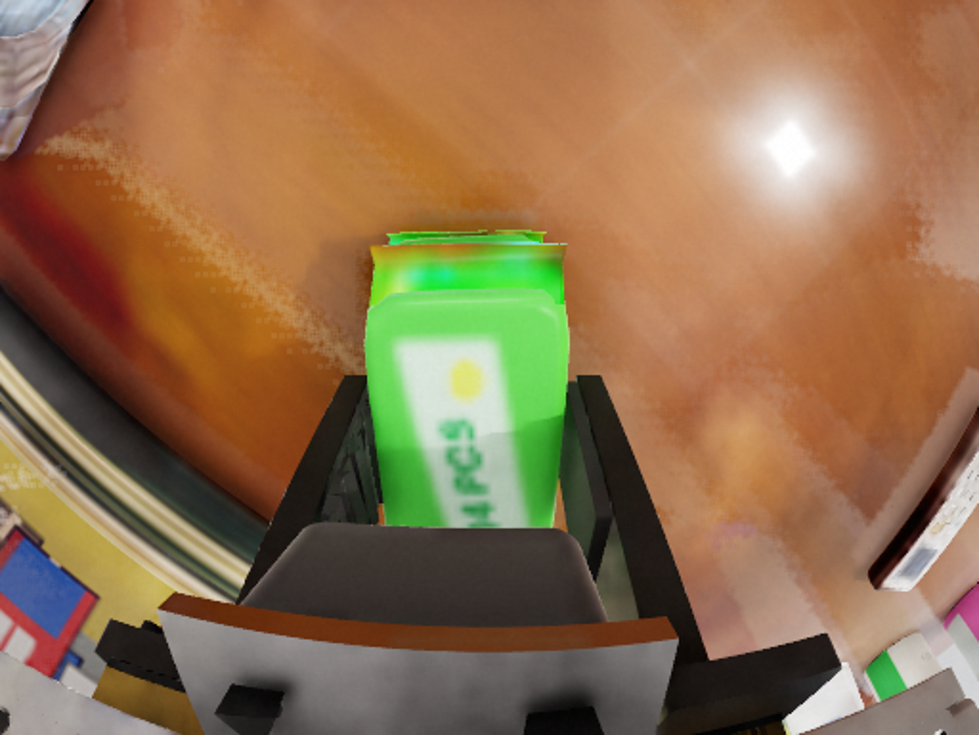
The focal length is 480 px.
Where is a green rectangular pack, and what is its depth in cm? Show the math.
Pixel: (433, 381)
Endpoints: (367, 385), (565, 385)
Size in the image = 565 − 367 = 198 px
Real size ≈ 4.4 cm
Depth = focal length × real size ÷ size in the image = 480 × 4.4 ÷ 198 = 10.7 cm
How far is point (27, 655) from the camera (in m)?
0.092
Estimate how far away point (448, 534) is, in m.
0.035
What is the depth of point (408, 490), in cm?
11.7
